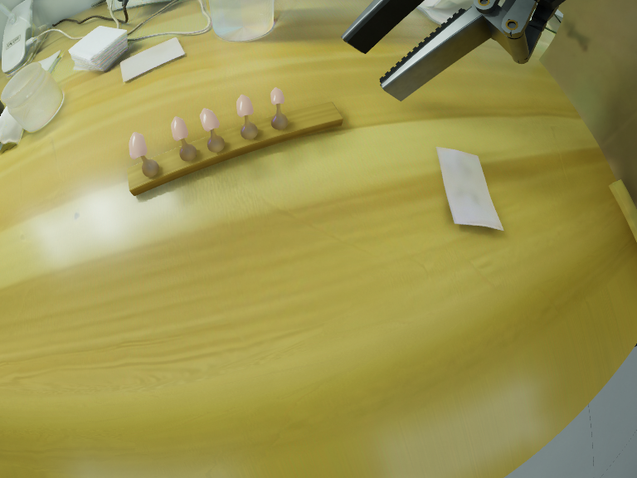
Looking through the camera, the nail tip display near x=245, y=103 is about 14.8 cm away.
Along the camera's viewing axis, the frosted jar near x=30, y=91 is 14.0 cm out.
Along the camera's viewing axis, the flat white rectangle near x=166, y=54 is 20.4 cm out.
